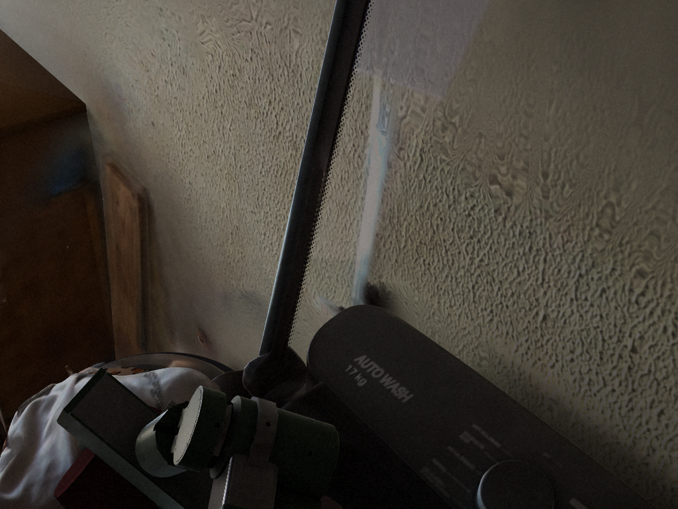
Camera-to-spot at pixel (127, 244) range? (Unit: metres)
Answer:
about 1.70 meters
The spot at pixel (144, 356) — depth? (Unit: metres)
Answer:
about 1.49 meters
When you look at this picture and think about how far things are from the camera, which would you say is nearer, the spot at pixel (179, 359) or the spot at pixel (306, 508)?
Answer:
the spot at pixel (306, 508)
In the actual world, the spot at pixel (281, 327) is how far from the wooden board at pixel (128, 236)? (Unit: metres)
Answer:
about 0.94 meters
